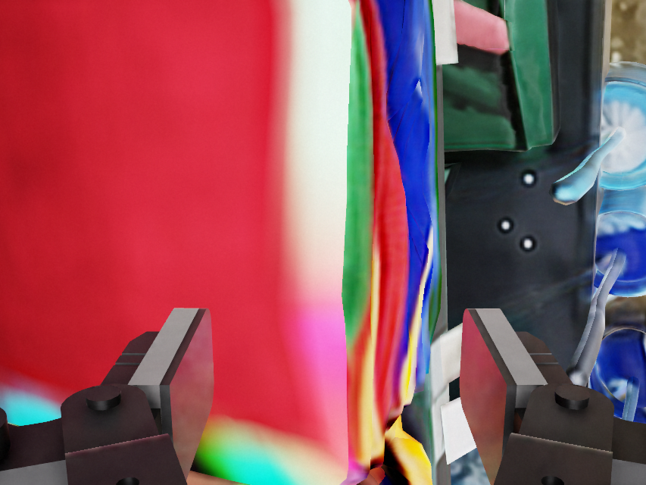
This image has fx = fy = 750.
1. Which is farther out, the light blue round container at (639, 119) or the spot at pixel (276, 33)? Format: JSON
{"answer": "light blue round container at (639, 119)"}
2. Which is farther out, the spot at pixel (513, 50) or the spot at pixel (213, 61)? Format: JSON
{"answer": "spot at pixel (513, 50)"}
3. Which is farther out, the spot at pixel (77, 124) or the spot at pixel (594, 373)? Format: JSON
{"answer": "spot at pixel (594, 373)"}
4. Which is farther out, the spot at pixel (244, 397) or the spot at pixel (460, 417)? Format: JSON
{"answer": "spot at pixel (460, 417)"}
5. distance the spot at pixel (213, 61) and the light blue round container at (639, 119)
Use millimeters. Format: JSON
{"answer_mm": 563}
